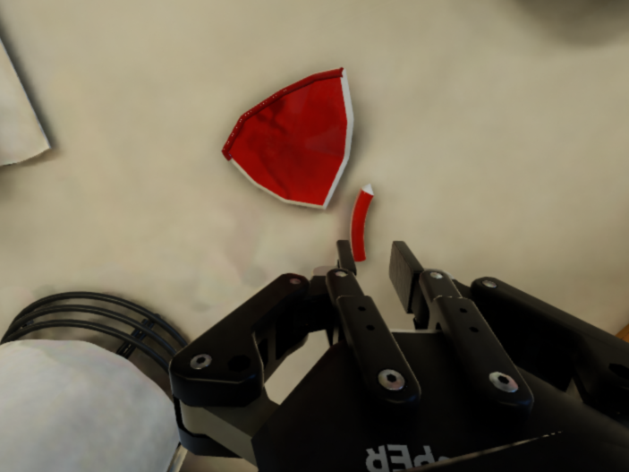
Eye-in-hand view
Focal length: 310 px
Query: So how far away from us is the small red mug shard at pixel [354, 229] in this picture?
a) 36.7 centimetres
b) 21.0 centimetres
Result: b
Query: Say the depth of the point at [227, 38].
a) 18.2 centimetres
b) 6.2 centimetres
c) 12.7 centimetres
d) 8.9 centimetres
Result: a
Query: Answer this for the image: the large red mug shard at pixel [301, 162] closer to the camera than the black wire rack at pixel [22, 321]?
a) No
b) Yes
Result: b
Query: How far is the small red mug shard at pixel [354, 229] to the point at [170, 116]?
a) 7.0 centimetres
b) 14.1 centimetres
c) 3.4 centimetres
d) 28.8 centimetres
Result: b
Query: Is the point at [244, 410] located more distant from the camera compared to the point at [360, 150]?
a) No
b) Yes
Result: a
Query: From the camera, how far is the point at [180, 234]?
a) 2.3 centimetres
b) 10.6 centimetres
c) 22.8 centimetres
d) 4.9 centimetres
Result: c
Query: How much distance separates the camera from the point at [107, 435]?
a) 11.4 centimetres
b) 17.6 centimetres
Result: b
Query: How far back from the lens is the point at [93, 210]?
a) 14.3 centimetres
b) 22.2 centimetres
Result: b
